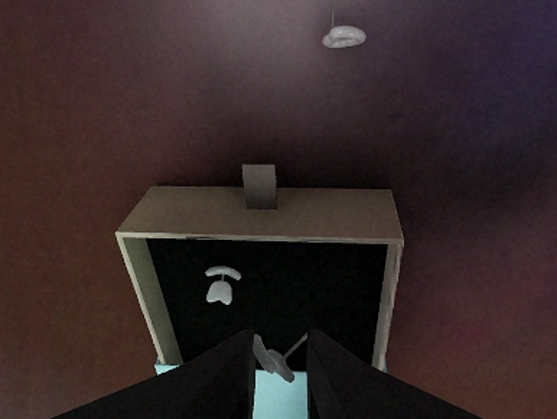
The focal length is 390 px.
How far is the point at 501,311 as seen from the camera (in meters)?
0.166

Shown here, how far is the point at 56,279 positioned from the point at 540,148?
0.207 meters

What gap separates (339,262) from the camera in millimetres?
135

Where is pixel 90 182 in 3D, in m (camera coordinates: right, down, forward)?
(-0.073, -0.010, 0.154)

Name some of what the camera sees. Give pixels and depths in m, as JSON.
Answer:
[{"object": "heart earring", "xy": [355, 33], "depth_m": 0.106}]

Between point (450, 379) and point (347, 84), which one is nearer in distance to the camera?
point (347, 84)

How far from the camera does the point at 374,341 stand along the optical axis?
0.155m

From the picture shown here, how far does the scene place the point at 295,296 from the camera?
146 mm

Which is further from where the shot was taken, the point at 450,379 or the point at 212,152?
the point at 450,379

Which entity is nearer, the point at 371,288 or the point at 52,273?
the point at 371,288

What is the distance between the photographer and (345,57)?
0.118 m

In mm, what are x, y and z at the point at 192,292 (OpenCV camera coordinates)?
(-33, 32, 151)

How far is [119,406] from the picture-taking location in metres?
0.044

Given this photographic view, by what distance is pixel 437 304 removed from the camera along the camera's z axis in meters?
0.168

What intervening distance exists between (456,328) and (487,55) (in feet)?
0.392

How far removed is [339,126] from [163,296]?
9.4 centimetres

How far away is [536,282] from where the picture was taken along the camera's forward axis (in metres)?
0.156
